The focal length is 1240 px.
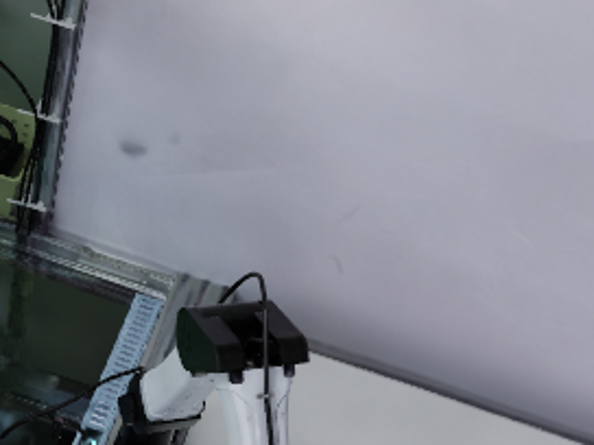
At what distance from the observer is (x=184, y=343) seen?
1227mm

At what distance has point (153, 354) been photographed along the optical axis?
66.44 inches

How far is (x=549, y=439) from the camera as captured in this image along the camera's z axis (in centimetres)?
175.2

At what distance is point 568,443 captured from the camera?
175.5cm

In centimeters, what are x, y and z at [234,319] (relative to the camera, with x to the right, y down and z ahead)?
(-6.1, 9.5, 121.6)

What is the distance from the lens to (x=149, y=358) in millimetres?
1675

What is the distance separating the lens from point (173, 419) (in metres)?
1.427

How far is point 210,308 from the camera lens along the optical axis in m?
1.221

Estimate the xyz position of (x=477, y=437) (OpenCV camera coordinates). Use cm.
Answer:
(24.8, 29.6, 172.2)

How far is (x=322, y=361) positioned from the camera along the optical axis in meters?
1.749

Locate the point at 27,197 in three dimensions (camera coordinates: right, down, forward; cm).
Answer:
(-37.5, -3.5, 173.1)

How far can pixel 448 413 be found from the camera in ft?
5.708
